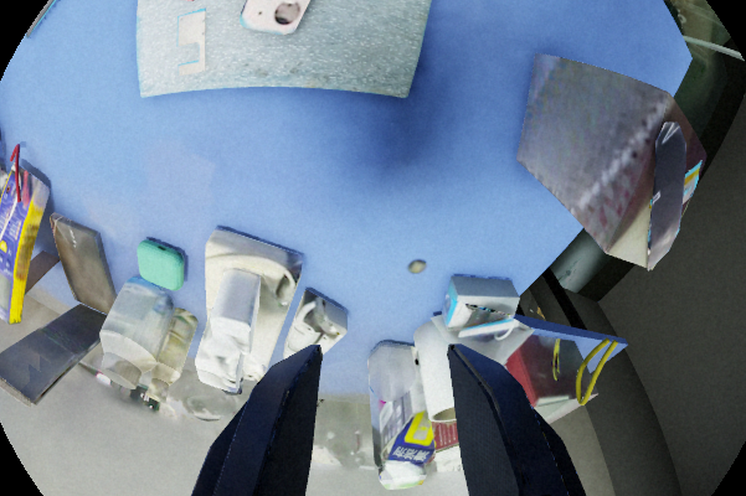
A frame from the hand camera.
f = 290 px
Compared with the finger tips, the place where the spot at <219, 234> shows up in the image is higher.
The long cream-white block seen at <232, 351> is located 141 millimeters from the end effector's fingertips.
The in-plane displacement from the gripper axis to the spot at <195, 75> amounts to 110 millimeters to the left and 106 millimeters up.
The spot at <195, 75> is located 178 millimeters from the end effector's fingertips.
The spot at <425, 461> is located 234 millimeters from the end effector's fingertips.
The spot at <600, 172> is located 126 millimeters from the end effector's fingertips.
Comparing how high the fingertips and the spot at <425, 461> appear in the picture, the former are higher.
